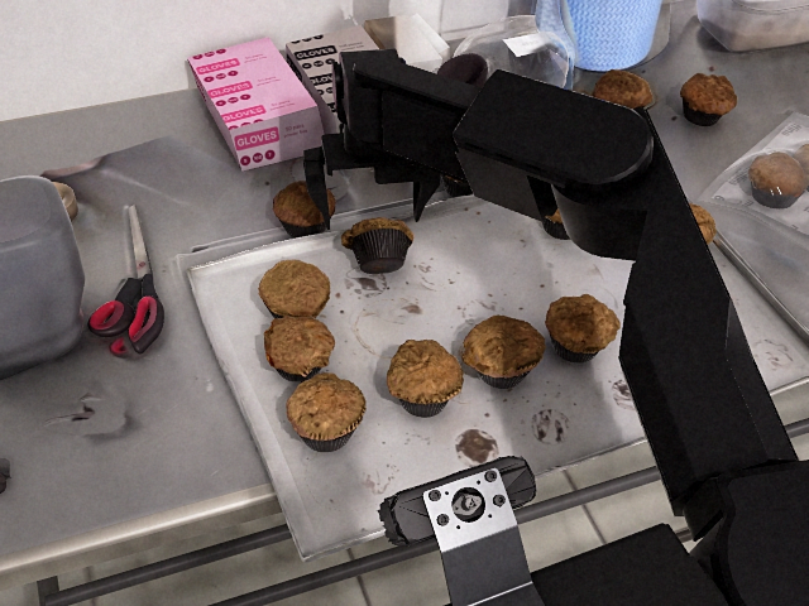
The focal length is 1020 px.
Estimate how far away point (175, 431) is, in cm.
103.3
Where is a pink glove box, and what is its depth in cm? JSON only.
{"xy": [263, 102], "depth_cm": 132.1}
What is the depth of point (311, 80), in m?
1.356
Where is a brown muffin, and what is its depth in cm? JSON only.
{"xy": [374, 253], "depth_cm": 115.0}
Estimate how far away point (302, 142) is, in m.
1.331
